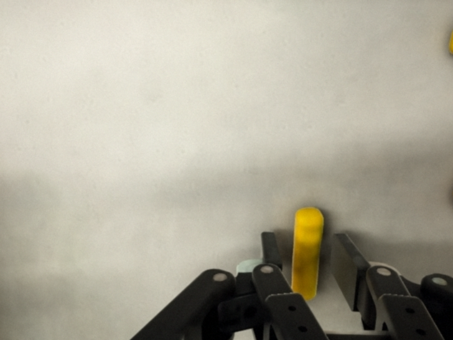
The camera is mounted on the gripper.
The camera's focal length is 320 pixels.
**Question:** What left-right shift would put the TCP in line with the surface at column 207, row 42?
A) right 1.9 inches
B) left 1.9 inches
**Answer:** B

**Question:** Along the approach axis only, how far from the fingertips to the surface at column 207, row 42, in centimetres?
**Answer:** 0.8 centimetres

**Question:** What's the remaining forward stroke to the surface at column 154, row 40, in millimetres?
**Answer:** 9 millimetres

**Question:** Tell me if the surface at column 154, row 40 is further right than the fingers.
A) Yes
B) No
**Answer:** B

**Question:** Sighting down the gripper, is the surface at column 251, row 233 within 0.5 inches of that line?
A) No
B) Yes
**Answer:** A

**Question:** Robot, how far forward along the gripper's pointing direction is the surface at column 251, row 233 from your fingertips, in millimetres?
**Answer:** 8 millimetres

